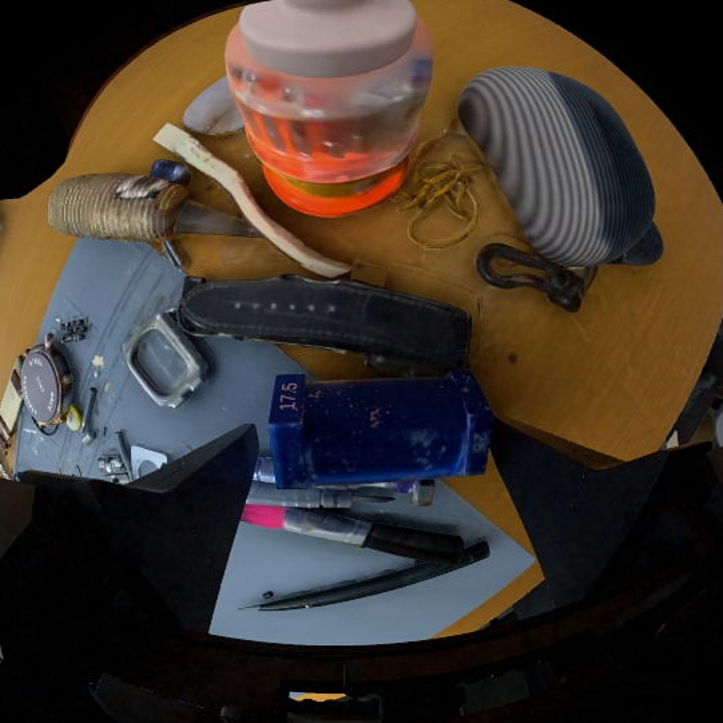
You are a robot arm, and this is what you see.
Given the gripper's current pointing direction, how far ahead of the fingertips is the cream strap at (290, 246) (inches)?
That'd be 0.5 in.
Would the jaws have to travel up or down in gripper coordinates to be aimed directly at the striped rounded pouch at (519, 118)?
Move the gripper up.
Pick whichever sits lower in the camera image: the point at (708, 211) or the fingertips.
In the camera image, the fingertips appear lower than the point at (708, 211).
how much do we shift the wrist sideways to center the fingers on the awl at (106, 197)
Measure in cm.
Roughly 10.5 cm left.
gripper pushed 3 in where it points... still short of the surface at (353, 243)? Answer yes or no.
No
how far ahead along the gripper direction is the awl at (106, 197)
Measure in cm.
I'd say 0.6 cm.
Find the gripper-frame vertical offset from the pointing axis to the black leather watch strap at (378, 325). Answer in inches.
It's 1.5 in up in the gripper's frame.
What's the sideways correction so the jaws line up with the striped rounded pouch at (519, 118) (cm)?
Should be 5.3 cm right.
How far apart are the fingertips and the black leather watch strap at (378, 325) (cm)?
Looks like 3.9 cm.
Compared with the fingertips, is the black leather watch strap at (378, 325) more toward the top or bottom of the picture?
The black leather watch strap at (378, 325) is closer to the top edge than the fingertips.
